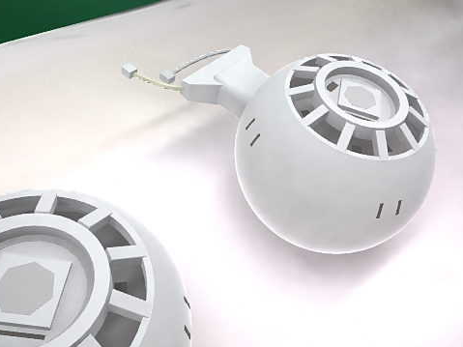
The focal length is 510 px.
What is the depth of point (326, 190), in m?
0.137
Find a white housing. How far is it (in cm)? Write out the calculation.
Pixel: (321, 126)
Edge pixels: (236, 171), (358, 57)
Apparent size = √((358 - 236)² + (171 - 57)²) = 167 px
Actual size ≈ 5.3 cm
Depth = focal length · actual size / apparent size = 510 · 5.3 / 167 = 16.2 cm
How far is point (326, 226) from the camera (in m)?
0.142
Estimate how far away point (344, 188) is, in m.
0.137
